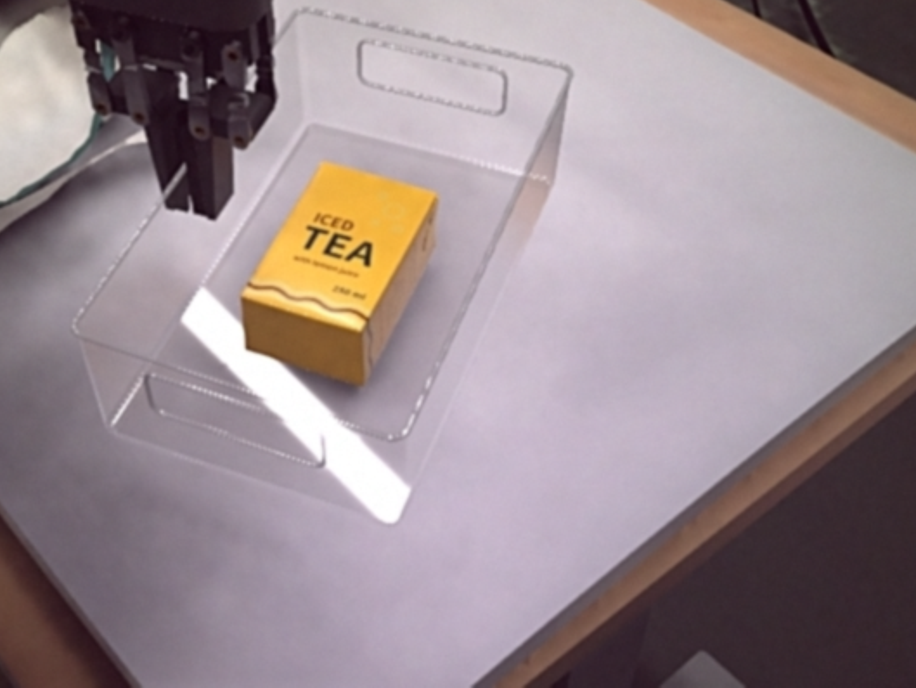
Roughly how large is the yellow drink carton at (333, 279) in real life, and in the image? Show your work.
Real size ~ 10.9 cm
Edge pixels: (290, 363), (386, 178)
Size in the image = sqrt((386 - 290)**2 + (363 - 178)**2) = 208 px
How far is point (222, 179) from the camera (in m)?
0.652
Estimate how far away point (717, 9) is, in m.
0.888
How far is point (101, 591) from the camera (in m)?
0.581
